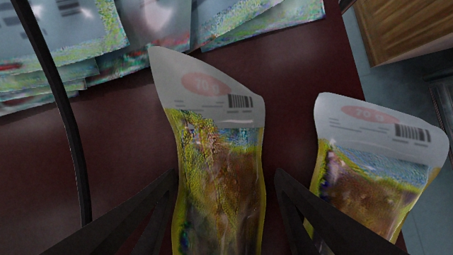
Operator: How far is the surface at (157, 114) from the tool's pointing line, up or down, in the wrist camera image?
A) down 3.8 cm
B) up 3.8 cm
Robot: B) up 3.8 cm
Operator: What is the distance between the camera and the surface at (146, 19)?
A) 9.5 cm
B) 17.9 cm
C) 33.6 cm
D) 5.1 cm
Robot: A) 9.5 cm
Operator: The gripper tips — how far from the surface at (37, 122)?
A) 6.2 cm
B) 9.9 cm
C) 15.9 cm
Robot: C) 15.9 cm
